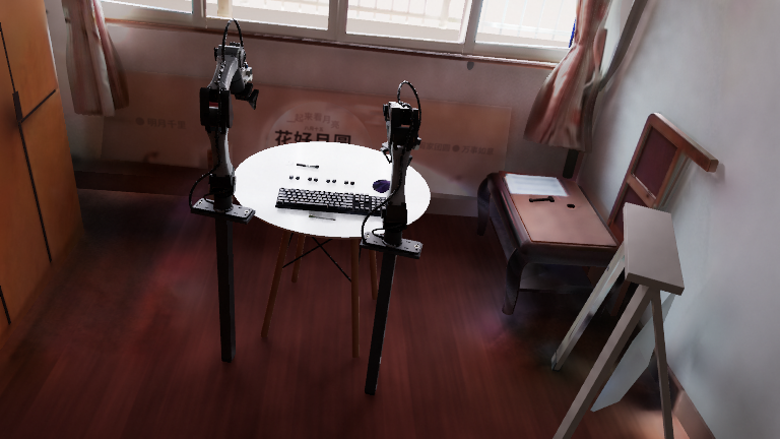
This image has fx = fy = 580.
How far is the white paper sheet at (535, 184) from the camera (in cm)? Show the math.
Real size ~ 31.4 cm
Edges: (507, 183), (561, 186)
Size in pixels = sqrt((561 - 507)**2 + (186 - 183)**2) = 54 px
Depth = focal length * real size / size in pixels = 580 * 31.4 / 54 = 337.3 cm
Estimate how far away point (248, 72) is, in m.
2.13
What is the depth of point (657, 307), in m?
1.72
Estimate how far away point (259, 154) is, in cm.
252.5
